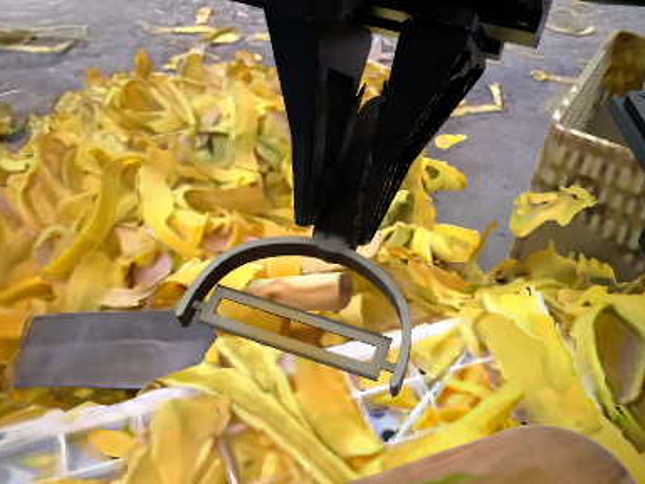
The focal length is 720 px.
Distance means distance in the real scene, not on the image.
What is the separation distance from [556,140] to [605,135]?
33.0cm

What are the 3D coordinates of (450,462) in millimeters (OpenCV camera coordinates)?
(54, 93, 301)

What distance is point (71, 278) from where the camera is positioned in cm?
65.3

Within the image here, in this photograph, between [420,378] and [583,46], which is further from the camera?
[583,46]

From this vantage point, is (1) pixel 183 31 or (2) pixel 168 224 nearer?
(2) pixel 168 224

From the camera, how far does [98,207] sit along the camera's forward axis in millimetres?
734

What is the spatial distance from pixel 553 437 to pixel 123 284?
1.419 ft

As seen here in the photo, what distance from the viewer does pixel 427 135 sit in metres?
0.264

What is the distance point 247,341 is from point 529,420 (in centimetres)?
18.6

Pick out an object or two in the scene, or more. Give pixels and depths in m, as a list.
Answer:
- peeler (335, 244): 0.259 m

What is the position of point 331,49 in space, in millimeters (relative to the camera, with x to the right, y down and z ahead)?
(3, -64, 240)

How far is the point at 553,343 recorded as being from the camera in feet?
1.563

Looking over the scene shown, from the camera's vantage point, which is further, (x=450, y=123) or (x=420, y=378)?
(x=450, y=123)

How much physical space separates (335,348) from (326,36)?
27.6 centimetres

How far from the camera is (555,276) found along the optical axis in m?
0.699

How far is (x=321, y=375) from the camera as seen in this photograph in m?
0.450

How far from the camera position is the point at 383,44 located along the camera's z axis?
1.576 meters

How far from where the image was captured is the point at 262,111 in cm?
98.9
